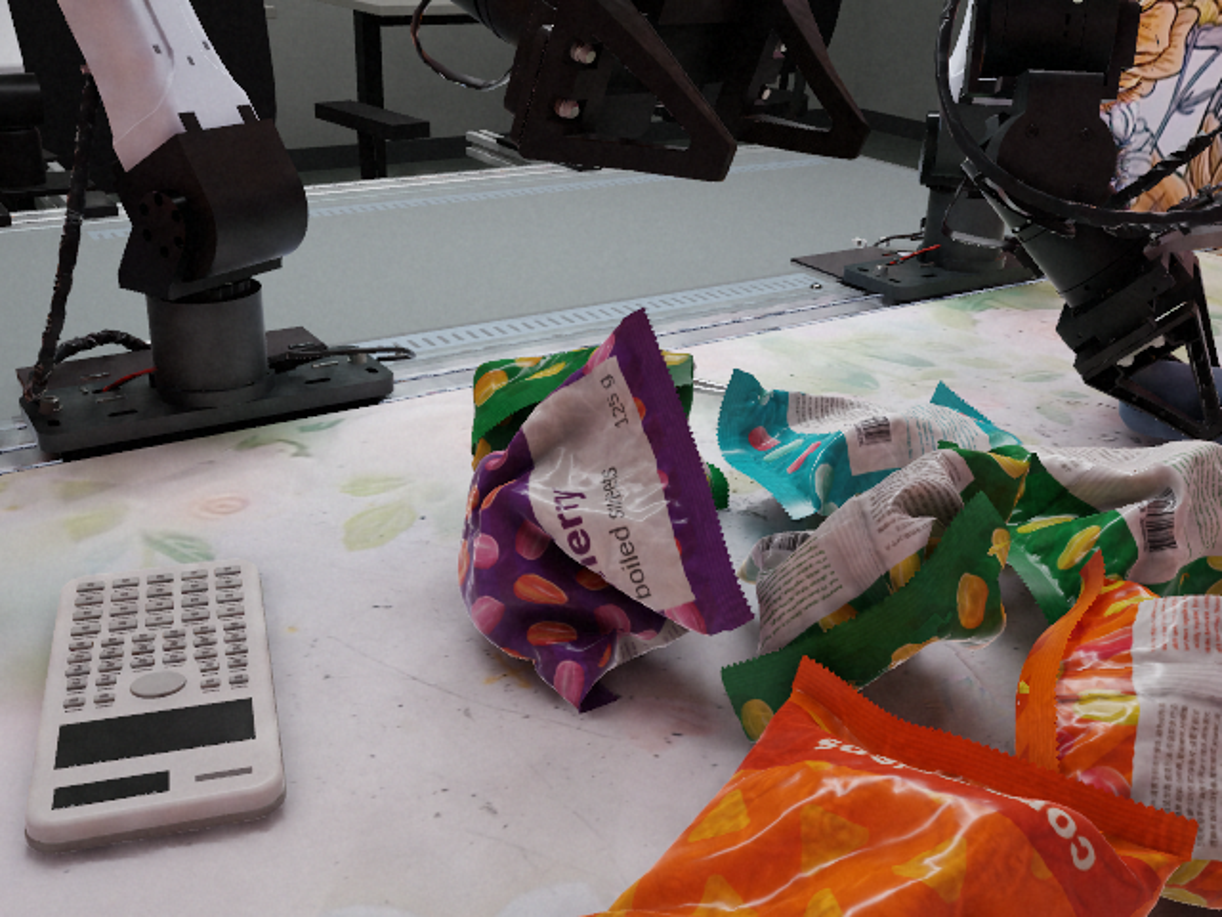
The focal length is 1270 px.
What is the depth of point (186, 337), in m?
0.686
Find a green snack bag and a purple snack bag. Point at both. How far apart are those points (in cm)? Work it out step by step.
Green snack bag: pixel (936, 514), depth ≈ 45.6 cm
Purple snack bag: pixel (602, 572), depth ≈ 46.4 cm
Gap in the image plane ≈ 12.2 cm
Depth gap = 46.4 − 45.6 = 0.8 cm
Distance = √(gap in the image plane² + depth gap²) = √(12.2² + 0.8²) = 12.2 cm
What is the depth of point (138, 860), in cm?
39.3
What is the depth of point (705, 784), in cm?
43.5
